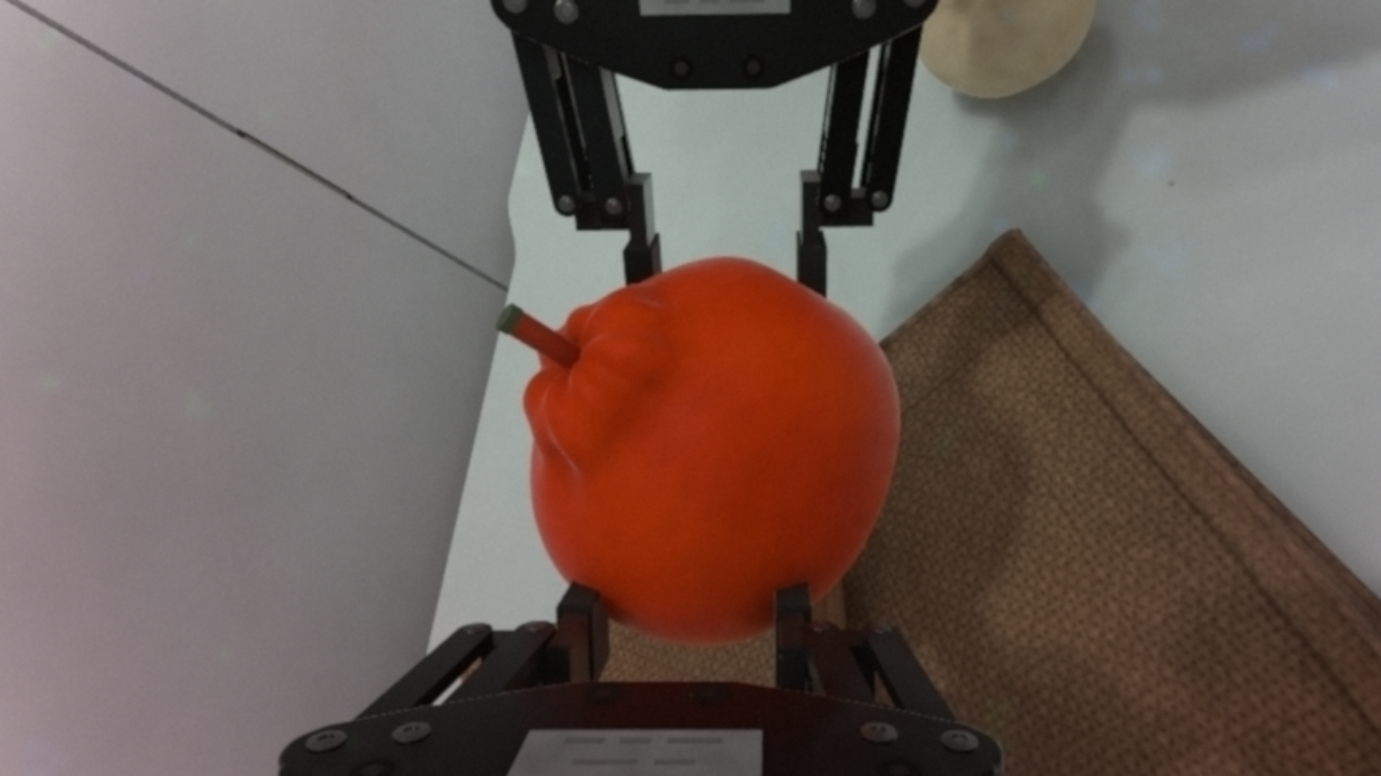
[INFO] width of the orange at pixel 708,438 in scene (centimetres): 7.7
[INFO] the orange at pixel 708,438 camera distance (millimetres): 160
